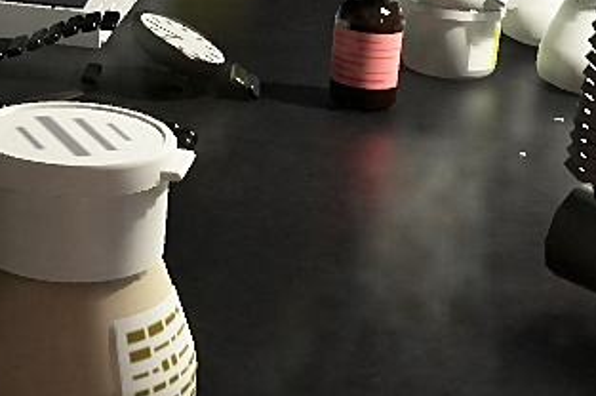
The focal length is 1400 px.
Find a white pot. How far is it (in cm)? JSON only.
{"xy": [475, 50], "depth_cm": 55.9}
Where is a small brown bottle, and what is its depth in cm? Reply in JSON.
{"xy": [364, 46], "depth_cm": 49.6}
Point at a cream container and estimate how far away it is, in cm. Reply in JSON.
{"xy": [35, 376], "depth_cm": 26.1}
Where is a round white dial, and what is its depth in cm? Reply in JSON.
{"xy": [198, 54], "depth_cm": 49.5}
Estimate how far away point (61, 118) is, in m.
0.272
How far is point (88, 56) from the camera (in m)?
0.532
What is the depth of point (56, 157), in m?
0.253
